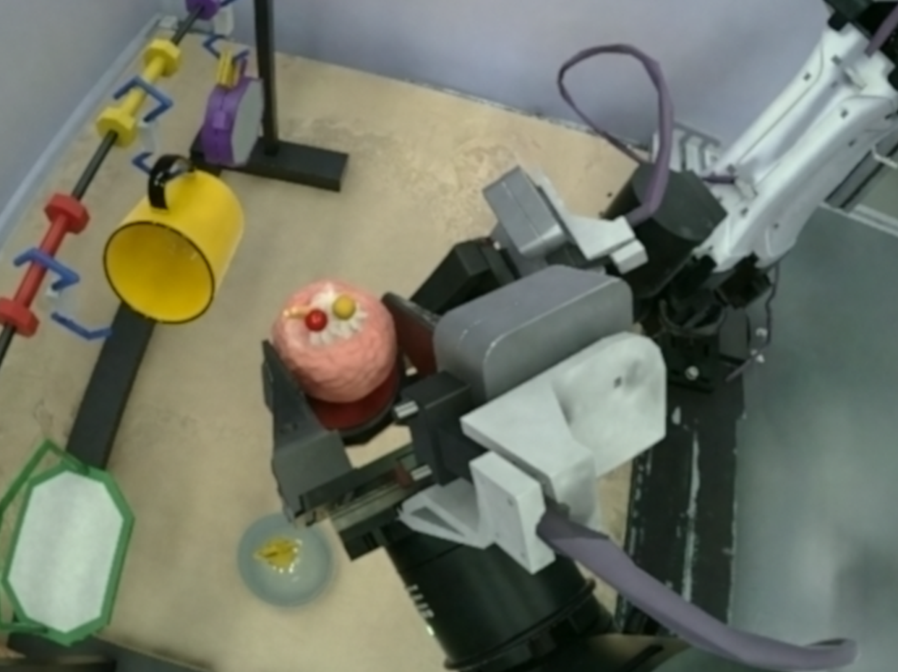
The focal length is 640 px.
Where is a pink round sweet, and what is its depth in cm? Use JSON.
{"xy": [321, 329], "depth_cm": 24.5}
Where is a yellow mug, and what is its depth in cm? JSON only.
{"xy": [156, 279], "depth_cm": 45.7}
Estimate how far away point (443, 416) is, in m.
0.131
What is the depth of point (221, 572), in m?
0.456
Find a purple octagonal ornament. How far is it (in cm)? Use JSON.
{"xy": [234, 91], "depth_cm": 48.4}
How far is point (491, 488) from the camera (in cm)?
10.9
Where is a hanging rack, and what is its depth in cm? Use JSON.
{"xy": [51, 659], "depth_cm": 27.9}
